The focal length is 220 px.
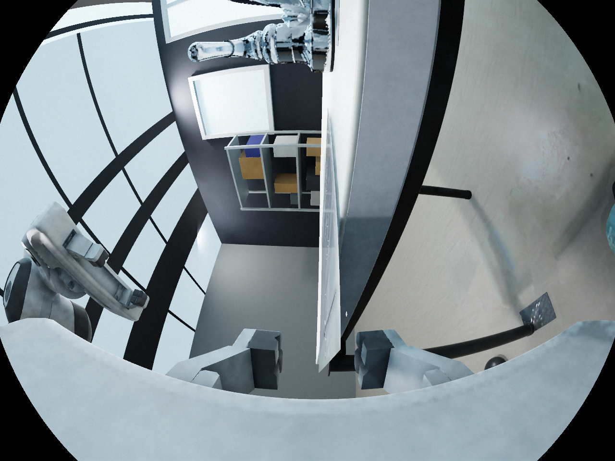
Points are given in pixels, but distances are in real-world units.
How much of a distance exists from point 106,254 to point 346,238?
0.713 feet

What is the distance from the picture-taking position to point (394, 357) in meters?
0.06

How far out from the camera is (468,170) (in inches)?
32.01

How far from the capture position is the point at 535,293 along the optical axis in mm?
413

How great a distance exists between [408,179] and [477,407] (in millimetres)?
141

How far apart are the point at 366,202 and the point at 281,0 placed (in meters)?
0.14

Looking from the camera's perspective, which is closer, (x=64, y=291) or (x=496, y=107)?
(x=64, y=291)

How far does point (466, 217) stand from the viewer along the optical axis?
847 millimetres

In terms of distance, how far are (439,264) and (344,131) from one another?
1.25 metres

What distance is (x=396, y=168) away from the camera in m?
0.08

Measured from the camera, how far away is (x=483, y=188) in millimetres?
716

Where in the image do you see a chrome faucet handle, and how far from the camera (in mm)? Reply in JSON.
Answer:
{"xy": [276, 41], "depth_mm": 123}

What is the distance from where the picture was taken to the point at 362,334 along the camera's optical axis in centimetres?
7.4

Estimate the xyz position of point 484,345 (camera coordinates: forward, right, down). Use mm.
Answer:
(395, 452, 294)

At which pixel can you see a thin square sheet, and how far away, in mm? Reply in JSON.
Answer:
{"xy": [333, 303], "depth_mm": 100}

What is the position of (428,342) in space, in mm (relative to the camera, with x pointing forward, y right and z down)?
(1081, 716, 665)

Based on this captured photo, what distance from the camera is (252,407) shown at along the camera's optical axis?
0.03 metres

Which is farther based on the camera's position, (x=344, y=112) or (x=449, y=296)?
(x=449, y=296)

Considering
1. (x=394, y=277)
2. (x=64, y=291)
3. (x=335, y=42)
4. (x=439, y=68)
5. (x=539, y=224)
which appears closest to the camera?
(x=439, y=68)
